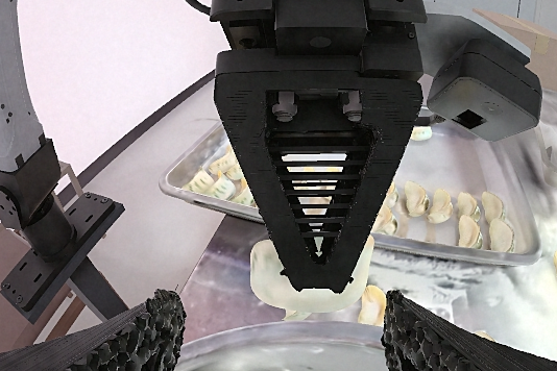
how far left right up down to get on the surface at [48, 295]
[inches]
left: 10.8, then down: 5.9
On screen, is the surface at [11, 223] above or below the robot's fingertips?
above
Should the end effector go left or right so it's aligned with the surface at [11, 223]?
left
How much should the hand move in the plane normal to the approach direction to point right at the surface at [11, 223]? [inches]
left: 11.6, then down: 2.3
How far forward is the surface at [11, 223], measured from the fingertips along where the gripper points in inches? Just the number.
5.0
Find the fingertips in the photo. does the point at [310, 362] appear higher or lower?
lower
